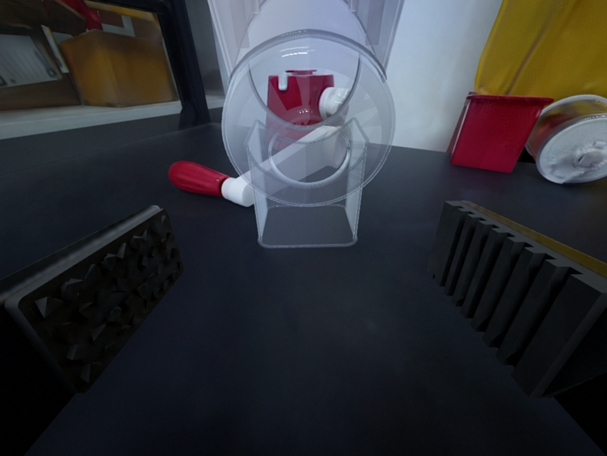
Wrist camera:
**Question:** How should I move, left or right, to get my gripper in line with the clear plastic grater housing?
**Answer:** left

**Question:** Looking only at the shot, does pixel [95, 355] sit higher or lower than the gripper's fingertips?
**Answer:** Lower

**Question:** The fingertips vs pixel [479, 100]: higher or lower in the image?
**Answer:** Lower

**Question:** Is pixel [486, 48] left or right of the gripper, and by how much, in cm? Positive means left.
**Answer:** -20.4

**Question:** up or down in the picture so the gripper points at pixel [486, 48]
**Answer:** up

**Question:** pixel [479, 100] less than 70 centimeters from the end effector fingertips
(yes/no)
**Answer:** Yes

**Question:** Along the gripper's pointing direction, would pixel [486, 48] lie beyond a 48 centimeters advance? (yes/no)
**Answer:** No

